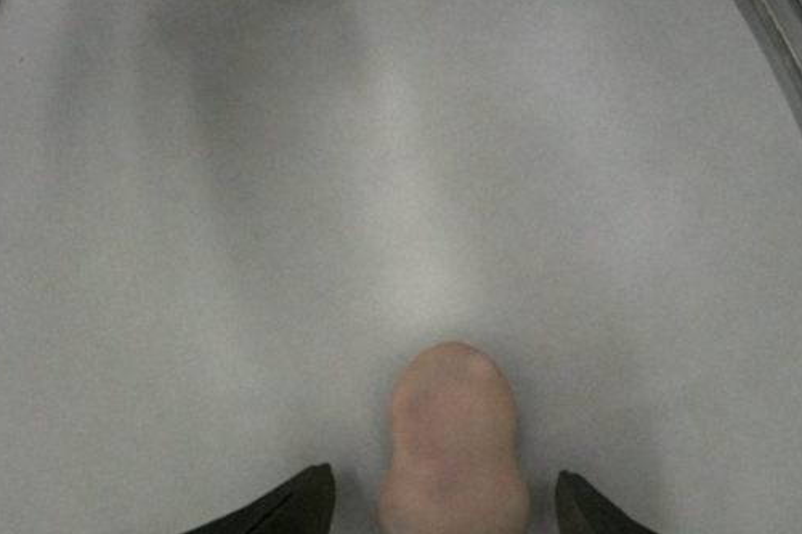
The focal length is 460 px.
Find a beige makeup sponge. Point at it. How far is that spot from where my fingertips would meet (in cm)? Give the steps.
Where the fingertips would meet: pixel (448, 468), depth ≈ 11.4 cm
Beige makeup sponge: pixel (453, 473), depth ≈ 10.0 cm
Ahead = object depth - fingertip depth = 10.0 - 11.4 = -1.4 cm
Right of the fingertips ≈ 0.2 cm
Down from the fingertips ≈ -0.5 cm
Total distance = √(ahead² + right² + down²) = √((-1.4)² + 0.2² + (-0.5)²) = 1.5 cm
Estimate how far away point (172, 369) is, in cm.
13.3
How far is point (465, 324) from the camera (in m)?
0.136
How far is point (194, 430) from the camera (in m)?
0.131
